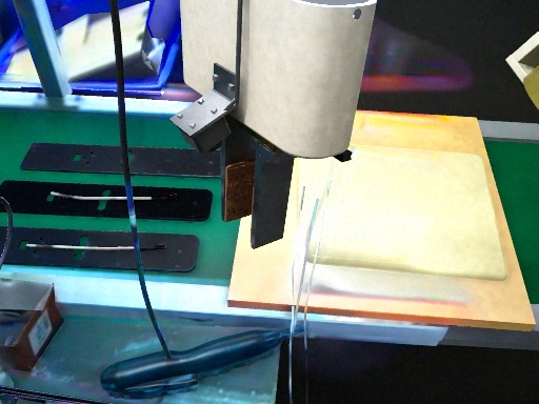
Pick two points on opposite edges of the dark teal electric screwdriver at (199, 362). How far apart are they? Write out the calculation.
Actual span: about 24.1 cm
Edge pixels: (101, 385), (280, 344)
Span in pixels = sqrt((280 - 101)^2 + (385 - 344)^2) = 184 px
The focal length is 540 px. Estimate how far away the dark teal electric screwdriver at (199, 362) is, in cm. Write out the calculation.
Depth = focal length * actual span / span in pixels = 540 * 24.1 / 184 = 70.7 cm
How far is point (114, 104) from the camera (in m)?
1.10
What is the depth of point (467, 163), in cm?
91.6
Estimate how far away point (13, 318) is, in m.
0.78
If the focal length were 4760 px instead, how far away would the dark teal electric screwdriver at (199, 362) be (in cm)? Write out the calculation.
Depth = focal length * actual span / span in pixels = 4760 * 24.1 / 184 = 623.5 cm
